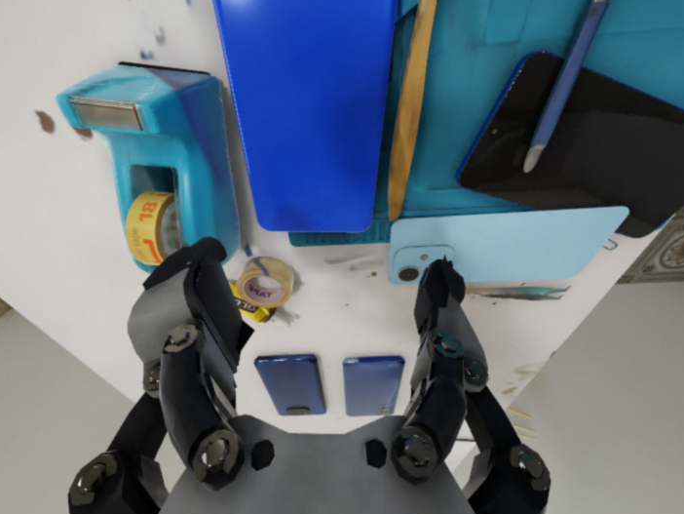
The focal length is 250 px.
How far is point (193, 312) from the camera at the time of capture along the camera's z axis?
0.080m

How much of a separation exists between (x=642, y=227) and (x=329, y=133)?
23.9cm

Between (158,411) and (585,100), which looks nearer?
(158,411)

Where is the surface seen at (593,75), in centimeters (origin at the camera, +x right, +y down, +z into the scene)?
(13.0, -9.5, 12.8)

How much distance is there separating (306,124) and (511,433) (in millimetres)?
147

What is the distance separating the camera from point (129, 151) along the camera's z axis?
0.119 meters

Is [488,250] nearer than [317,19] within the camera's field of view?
No

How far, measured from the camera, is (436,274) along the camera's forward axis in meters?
0.114

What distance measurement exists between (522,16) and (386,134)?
81 millimetres

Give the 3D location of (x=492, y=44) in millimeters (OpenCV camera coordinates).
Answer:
(77, -110, 126)

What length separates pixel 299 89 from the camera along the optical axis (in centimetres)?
11.8

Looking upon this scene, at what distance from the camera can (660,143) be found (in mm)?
151

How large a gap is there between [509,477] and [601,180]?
0.193 m

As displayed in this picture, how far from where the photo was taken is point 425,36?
0.364ft

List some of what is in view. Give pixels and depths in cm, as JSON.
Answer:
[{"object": "blue tape dispenser", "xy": [166, 190], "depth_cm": 15.5}, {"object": "dark blue phone", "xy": [370, 391], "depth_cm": 35.4}, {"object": "light blue back cover", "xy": [520, 235], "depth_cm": 19.2}, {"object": "bright blue phone", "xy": [285, 43], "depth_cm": 10.7}, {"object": "wooden brush", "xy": [419, 61], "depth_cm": 11.7}, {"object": "black screen phone", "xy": [642, 136], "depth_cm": 14.8}]

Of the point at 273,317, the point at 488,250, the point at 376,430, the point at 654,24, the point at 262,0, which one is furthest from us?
the point at 273,317

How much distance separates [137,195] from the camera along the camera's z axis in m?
0.132

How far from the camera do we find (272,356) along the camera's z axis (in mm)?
304
